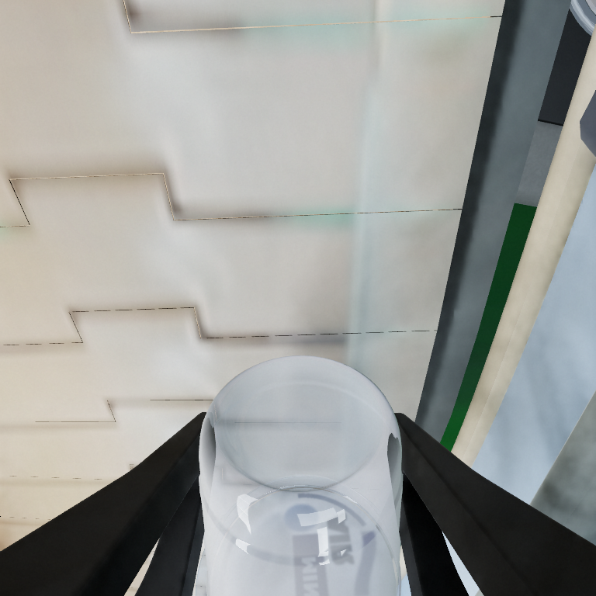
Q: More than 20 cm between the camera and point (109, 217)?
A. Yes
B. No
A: B. No
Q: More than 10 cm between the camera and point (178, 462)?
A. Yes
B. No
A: B. No
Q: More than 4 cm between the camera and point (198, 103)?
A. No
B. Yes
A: B. Yes
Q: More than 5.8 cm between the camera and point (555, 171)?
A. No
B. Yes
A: B. Yes
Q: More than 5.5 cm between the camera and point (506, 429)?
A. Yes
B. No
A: A. Yes
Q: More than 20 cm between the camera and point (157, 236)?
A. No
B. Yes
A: A. No
